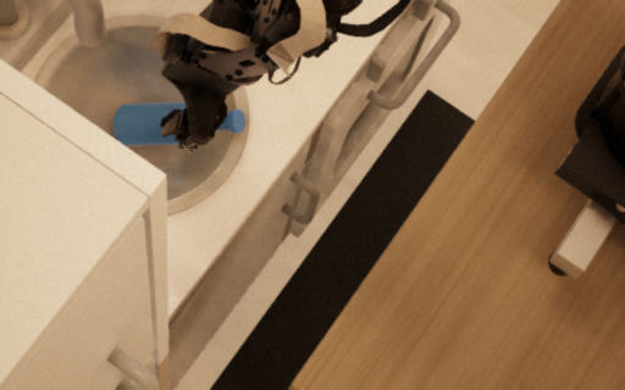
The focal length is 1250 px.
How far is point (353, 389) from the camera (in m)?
0.775
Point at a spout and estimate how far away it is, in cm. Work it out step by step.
Location: (95, 34)
Edge pixels: (74, 25), (103, 16)
Size in pixels = √((103 - 74)² + (25 - 16)²) = 30 px
Physical size ≈ 2.0 cm
Distance from the camera = focal length × physical size / size in pixels = 1250 × 2.0 / 30 = 83.3 cm
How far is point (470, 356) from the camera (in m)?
0.790
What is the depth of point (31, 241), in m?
0.498
